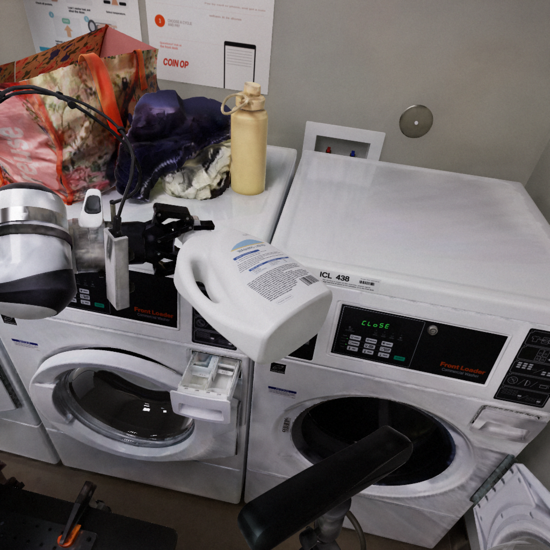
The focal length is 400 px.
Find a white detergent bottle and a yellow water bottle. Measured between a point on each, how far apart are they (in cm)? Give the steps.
White detergent bottle: pixel (257, 274), depth ≈ 58.8 cm
Yellow water bottle: pixel (252, 138), depth ≈ 95.5 cm
Gap in the image plane ≈ 32.2 cm
Depth gap = 95.5 - 58.8 = 36.7 cm
Straight-line distance = sqrt(gap in the image plane^2 + depth gap^2) = sqrt(32.2^2 + 36.7^2) = 48.8 cm
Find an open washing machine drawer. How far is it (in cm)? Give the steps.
Pixel: (198, 399)
Edge pixels: (179, 382), (233, 392)
Size in the image = sqrt((233 - 179)^2 + (392 - 382)^2) = 55 px
True size ≈ 12.9 cm
Distance = focal length * true size / size in the image = 400 * 12.9 / 55 = 93.8 cm
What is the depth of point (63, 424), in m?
1.215
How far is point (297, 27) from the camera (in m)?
1.244
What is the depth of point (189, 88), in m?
1.415
